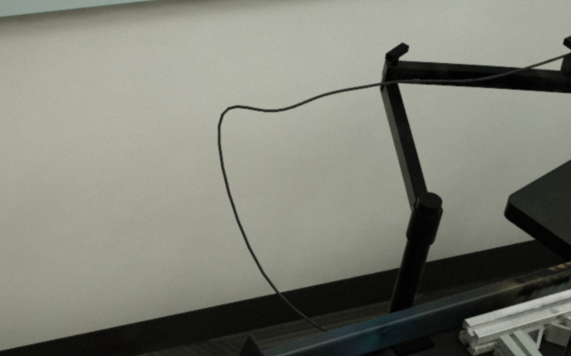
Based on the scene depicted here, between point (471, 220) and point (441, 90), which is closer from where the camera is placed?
point (441, 90)

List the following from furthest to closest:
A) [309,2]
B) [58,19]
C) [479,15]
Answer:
[479,15], [309,2], [58,19]

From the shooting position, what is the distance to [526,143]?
10.486 ft

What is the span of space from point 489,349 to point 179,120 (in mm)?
868

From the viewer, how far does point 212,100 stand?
108.22 inches

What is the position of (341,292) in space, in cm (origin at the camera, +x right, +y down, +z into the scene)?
(12.0, 24.8, 325.6)

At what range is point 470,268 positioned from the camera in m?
3.392

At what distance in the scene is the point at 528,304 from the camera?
2.146m

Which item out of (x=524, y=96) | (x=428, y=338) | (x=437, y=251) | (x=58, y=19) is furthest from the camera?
(x=437, y=251)

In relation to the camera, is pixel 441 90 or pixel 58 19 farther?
pixel 441 90

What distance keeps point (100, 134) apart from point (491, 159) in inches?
35.90

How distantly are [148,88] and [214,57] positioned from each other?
12.9 cm

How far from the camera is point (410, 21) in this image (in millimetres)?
2824

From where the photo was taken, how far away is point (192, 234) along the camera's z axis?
116.32 inches

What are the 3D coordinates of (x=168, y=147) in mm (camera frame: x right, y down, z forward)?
(-216, -57, 2778)

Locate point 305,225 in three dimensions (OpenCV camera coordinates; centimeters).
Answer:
(4.1, 9.7, 307.4)

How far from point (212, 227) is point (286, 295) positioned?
305mm

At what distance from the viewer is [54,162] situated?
8.820 ft

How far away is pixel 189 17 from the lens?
260.1 cm

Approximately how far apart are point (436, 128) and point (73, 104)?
800mm

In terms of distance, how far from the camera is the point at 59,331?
2977mm

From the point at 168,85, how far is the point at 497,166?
856 millimetres

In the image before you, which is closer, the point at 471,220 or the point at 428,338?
the point at 428,338
